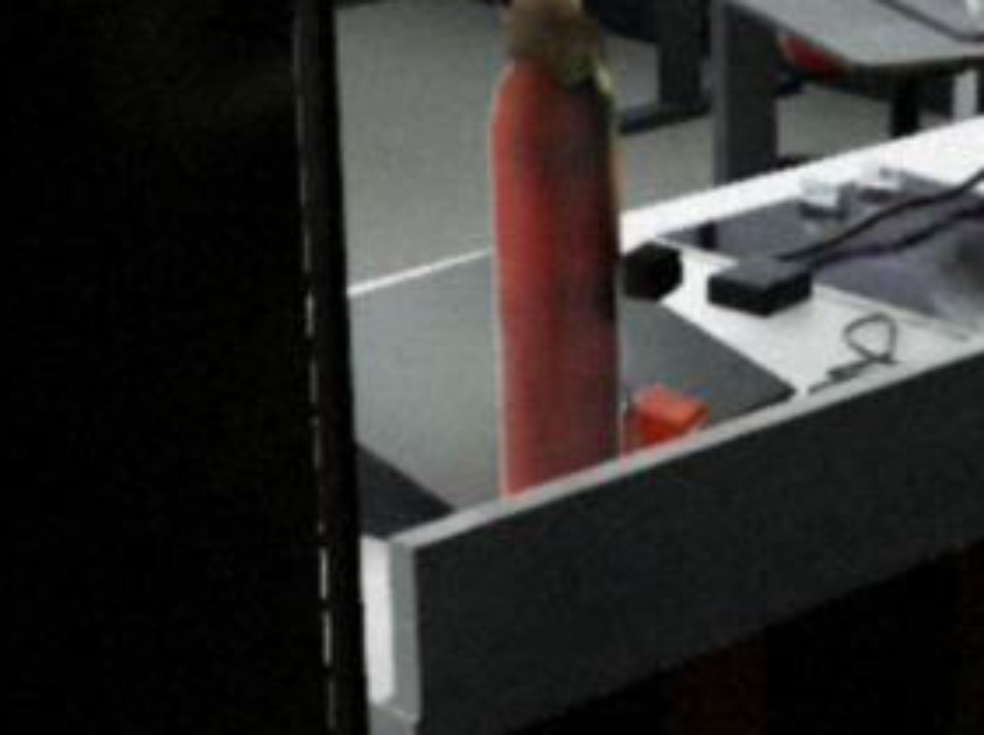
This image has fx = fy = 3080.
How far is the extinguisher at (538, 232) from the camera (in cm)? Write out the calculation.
Physical span ≈ 7.7 cm
Endpoints: (490, 234), (622, 229)
Span in the image = √((622 − 490)² + (234 − 229)²) = 132 px
Distance from the camera = focal length × physical span / span in the image = 3080 × 7.7 / 132 = 179.7 cm
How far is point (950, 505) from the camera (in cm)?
197.2
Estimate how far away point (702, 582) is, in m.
1.816
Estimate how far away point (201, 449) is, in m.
1.531
